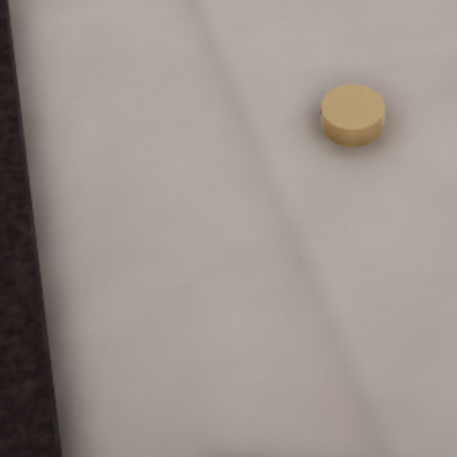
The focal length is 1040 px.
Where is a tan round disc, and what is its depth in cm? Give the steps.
Pixel: (359, 118)
Opposite edges: (321, 115), (384, 115)
Size in the image = 384 - 321 = 63 px
Physical size ~ 2.0 cm
Distance = focal length * physical size / size in the image = 1040 * 2.0 / 63 = 33.0 cm
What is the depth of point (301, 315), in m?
0.28
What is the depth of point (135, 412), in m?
0.27
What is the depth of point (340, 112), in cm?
32.4
